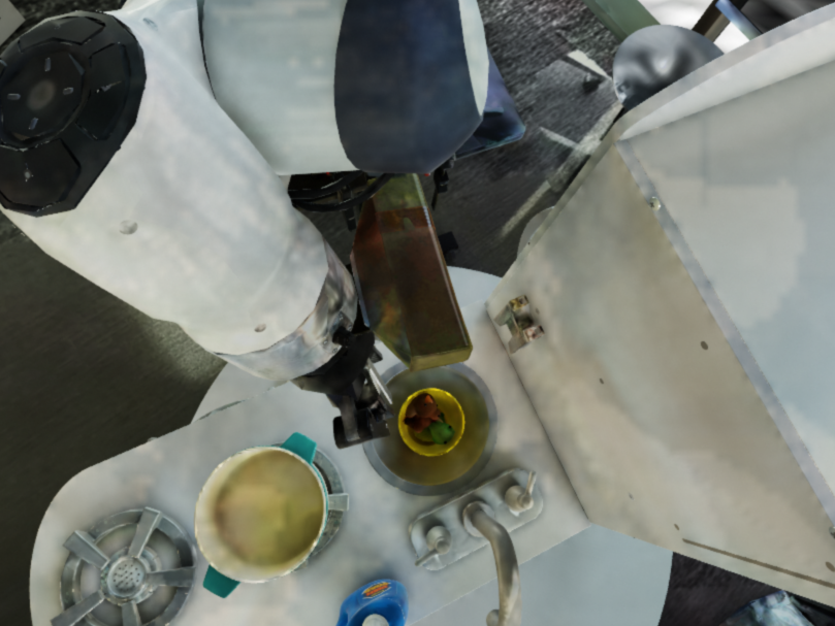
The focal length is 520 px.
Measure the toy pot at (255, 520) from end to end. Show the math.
Actual size ~ 12.8 cm
Edges: (195, 536), (328, 492)
Apparent size = sqrt((328 - 195)**2 + (536 - 492)**2) = 140 px
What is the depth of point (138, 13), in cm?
19.1
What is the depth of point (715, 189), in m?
0.302
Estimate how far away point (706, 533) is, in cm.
37.7
